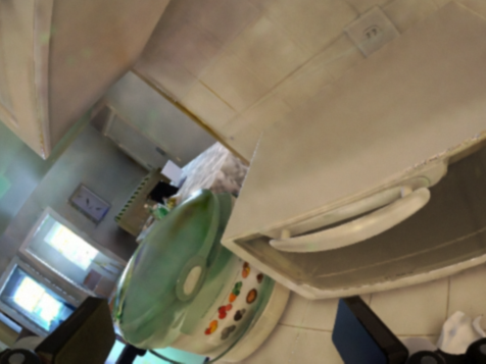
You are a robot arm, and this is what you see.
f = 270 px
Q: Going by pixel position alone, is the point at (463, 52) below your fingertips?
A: No.
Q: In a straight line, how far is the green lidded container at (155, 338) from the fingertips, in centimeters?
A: Roughly 30.9 centimeters.
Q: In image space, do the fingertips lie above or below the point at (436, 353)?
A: In the frame, the fingertips are above the point at (436, 353).
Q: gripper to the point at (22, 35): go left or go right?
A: From what I can see, left.
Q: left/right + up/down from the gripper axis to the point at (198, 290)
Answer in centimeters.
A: Move the gripper 3.6 centimeters to the left and 12.6 centimeters down.
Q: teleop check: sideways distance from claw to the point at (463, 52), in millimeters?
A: Close to 203 millimeters to the right.
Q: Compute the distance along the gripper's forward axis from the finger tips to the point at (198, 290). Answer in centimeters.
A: 23.4 centimeters along the approach axis.
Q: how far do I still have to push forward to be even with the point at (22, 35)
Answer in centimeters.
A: Approx. 8.1 centimeters.
